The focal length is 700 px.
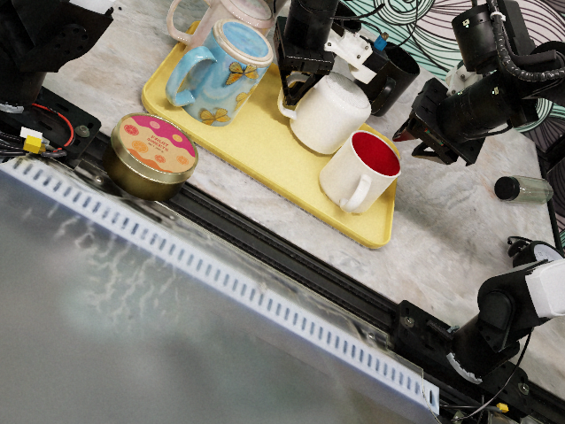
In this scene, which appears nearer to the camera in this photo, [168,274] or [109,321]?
[109,321]

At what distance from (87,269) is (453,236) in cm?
59.7

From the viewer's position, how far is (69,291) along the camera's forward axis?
2.096 ft

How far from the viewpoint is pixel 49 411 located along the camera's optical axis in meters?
0.558

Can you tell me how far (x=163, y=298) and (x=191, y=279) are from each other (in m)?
0.045

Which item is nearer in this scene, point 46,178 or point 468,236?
point 46,178

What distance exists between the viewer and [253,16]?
3.034ft

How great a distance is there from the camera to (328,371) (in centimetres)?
74.4

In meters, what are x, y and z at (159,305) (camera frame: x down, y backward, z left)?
(0.091, -0.682, 0.119)

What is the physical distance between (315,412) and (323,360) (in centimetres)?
6.6

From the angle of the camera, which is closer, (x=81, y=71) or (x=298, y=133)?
(x=81, y=71)

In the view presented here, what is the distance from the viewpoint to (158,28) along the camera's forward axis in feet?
3.293

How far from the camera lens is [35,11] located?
650 mm

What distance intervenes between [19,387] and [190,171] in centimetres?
29.7

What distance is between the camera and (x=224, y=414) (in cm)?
64.1

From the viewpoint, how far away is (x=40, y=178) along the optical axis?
70.6 cm

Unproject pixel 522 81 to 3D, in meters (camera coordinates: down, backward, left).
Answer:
(-0.134, -0.715, -0.247)
